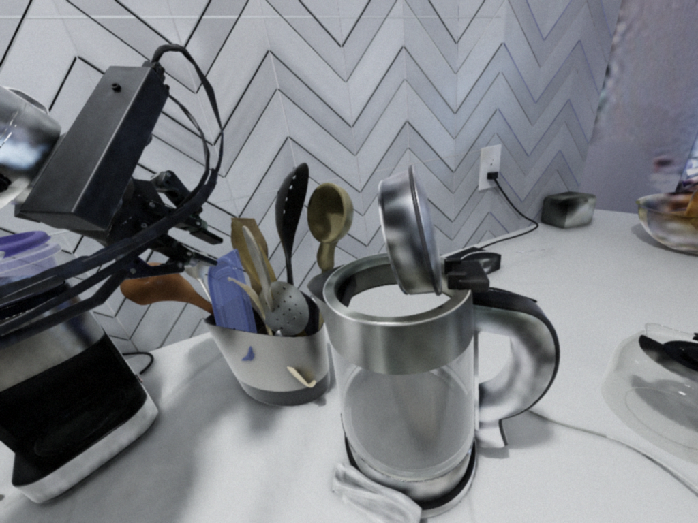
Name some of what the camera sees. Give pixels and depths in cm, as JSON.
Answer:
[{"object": "black slotted spoon", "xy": [299, 183], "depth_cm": 31.5}, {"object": "cream rice paddle", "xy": [255, 300], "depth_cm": 33.2}, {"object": "clear bag", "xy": [395, 511], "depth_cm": 24.7}, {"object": "clear glass container", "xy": [427, 436], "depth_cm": 20.8}, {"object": "purple container lid", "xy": [23, 242], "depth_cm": 27.4}]

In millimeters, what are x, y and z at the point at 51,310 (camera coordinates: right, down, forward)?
(-347, 58, 287)

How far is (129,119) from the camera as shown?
0.591 feet

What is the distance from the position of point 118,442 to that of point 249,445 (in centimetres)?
19.0

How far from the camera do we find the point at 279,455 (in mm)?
327

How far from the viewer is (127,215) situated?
248 millimetres

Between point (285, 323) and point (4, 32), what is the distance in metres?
0.58

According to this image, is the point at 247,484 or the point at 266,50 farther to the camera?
the point at 266,50

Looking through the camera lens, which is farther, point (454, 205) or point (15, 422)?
point (454, 205)

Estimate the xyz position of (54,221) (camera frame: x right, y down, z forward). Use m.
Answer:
(-0.189, -0.026, 0.158)

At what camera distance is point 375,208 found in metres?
0.66

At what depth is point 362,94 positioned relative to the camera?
55.6cm

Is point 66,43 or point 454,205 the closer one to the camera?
point 66,43

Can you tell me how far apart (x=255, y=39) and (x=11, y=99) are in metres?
0.42

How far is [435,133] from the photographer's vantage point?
65.2cm

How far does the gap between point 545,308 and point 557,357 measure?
0.37 m

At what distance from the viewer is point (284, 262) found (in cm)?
61.9

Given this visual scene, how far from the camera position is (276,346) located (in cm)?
32.7
